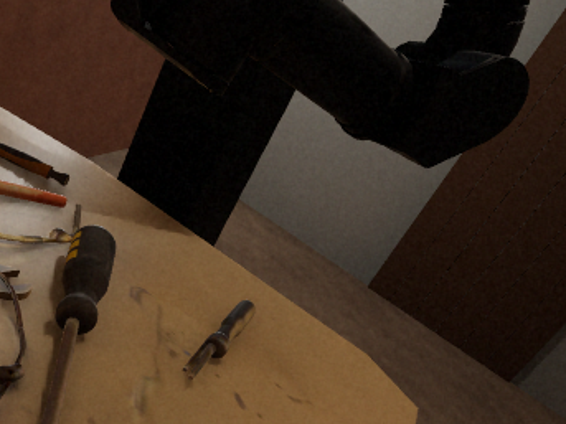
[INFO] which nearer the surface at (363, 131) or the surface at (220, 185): the surface at (363, 131)
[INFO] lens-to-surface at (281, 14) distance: 416 millimeters
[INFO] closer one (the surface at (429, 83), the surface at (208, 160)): the surface at (429, 83)
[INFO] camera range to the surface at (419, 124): 499 millimeters
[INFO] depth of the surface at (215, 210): 897 millimeters
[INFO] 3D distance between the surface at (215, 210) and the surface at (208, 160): 128 millimeters
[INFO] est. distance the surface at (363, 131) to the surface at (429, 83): 67 millimeters
